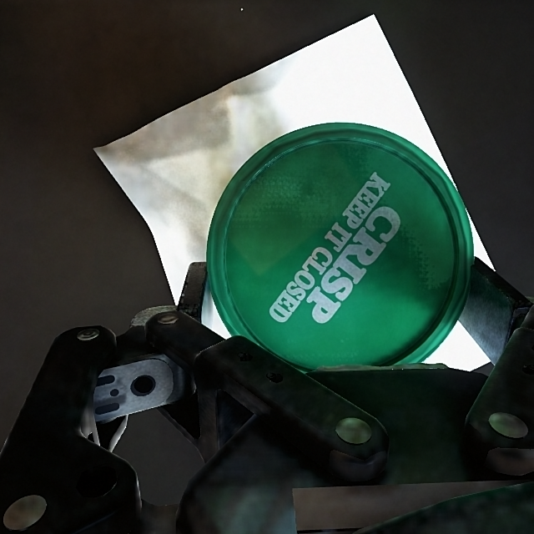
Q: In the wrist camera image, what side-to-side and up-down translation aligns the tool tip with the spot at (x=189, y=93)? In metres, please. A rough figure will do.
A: 0.06 m to the left / 0.06 m up
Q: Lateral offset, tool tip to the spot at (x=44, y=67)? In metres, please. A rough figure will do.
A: 0.12 m to the left
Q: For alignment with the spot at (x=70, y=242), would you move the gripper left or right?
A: Left
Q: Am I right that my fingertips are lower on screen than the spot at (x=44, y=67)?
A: Yes
